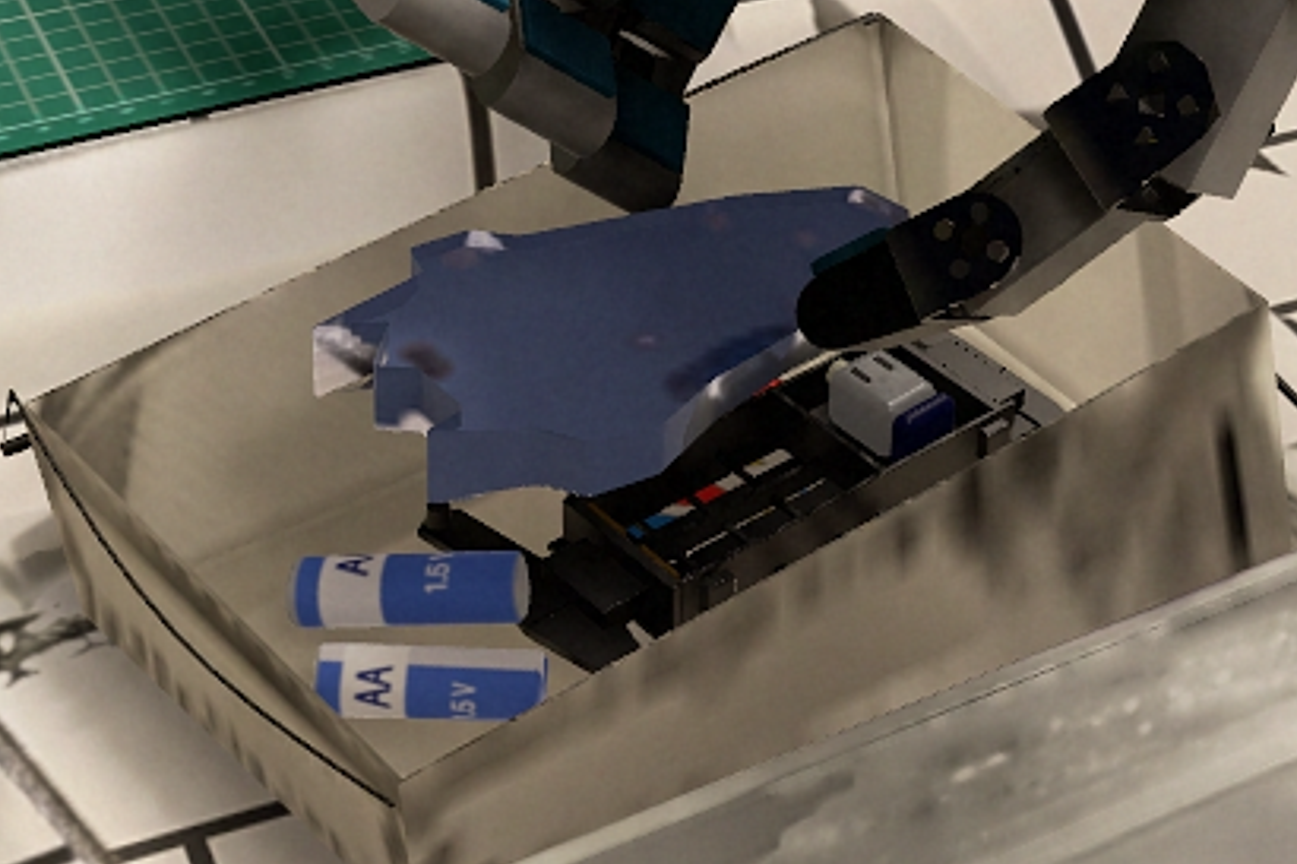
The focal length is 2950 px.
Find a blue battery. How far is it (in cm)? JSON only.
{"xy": [431, 593], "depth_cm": 60.1}
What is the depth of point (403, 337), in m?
0.588
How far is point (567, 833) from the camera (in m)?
0.558
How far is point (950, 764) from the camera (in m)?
0.561
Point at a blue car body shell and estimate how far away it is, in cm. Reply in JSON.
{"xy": [520, 359], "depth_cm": 58.5}
